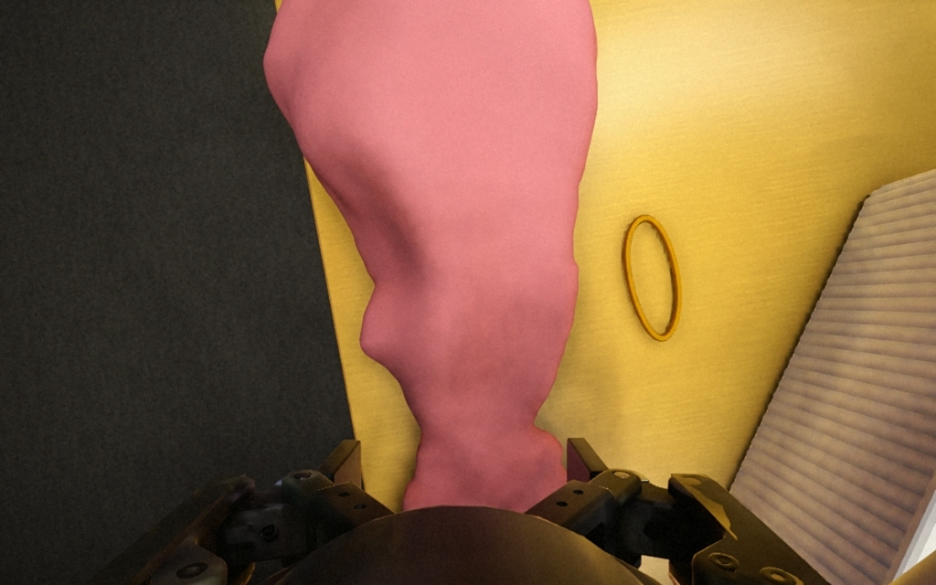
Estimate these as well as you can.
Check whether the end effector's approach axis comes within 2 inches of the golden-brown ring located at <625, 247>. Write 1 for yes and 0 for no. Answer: 0
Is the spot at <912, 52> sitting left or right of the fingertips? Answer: right
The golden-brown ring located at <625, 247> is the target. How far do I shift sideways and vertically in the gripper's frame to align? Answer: 3.2 inches to the right, 3.6 inches up
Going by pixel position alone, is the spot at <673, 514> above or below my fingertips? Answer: below
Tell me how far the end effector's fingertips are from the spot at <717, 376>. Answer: 5.5 inches
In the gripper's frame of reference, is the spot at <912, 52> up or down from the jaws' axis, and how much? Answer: 7.5 inches up
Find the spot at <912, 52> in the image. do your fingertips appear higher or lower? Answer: lower
